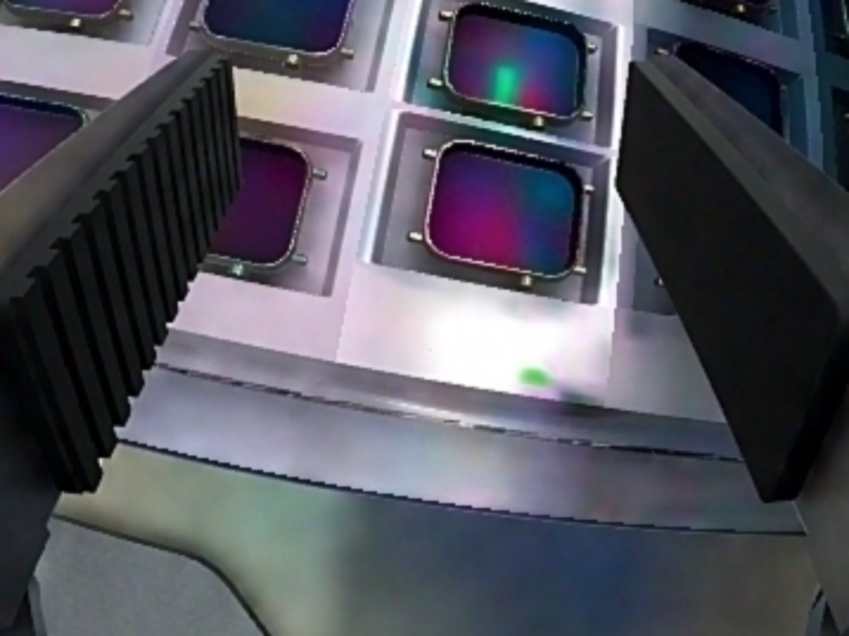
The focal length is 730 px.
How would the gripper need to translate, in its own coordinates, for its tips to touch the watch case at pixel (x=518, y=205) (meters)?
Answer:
0.026 right, 0.062 down and 0.091 forward
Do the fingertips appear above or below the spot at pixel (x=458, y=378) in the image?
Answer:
above
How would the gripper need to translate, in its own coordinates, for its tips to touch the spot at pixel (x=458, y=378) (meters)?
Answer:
0.008 right, 0.094 down and 0.050 forward
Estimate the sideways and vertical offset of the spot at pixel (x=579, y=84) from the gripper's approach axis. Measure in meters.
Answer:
0.048 right and 0.033 down
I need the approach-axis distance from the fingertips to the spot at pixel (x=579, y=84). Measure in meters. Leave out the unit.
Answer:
0.122
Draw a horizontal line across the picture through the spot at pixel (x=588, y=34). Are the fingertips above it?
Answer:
no
